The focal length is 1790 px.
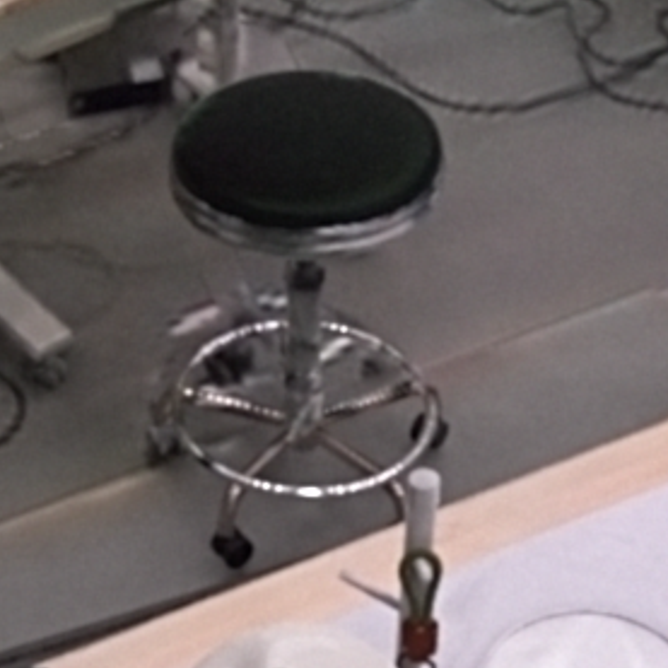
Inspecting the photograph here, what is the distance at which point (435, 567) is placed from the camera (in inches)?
46.21

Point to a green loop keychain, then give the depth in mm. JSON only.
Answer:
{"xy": [418, 628], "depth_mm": 1204}

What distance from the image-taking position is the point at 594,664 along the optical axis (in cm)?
134.6

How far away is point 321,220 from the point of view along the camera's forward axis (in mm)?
2001

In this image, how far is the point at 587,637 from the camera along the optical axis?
4.481 feet

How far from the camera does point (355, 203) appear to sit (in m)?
2.007

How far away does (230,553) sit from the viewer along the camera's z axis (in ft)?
7.351
